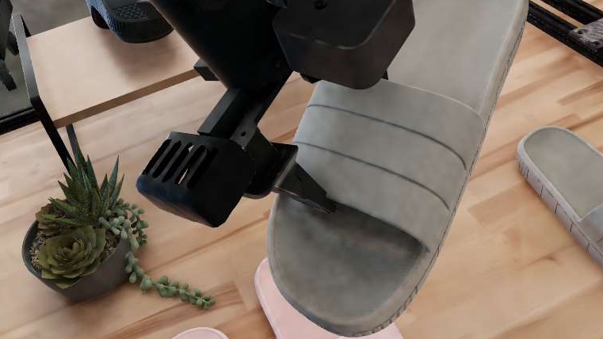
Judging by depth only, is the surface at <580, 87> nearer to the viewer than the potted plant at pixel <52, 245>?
No.

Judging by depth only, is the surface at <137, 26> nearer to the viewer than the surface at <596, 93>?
Yes.

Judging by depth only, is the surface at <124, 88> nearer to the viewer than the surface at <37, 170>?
Yes.

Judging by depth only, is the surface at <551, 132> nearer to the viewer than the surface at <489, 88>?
No.

